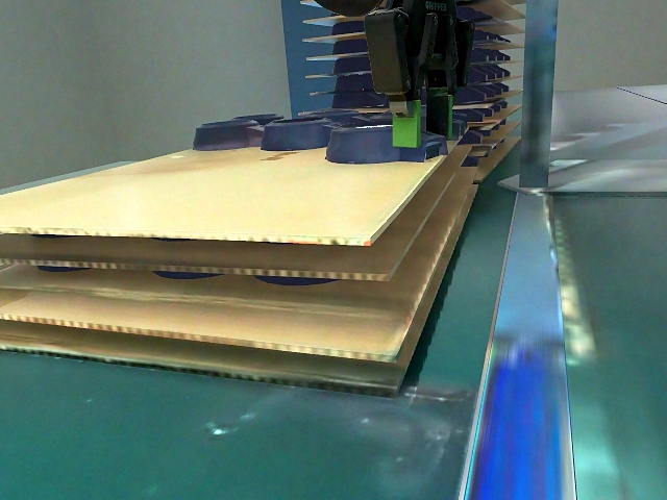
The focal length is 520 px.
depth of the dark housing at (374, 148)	45.6 cm
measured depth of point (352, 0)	52.1 cm
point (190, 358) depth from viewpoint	32.9 cm
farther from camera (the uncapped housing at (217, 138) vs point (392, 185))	the uncapped housing at (217, 138)
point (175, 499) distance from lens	22.2 cm
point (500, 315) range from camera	35.9 cm
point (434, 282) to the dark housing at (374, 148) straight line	12.8 cm
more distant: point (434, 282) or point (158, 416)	point (434, 282)
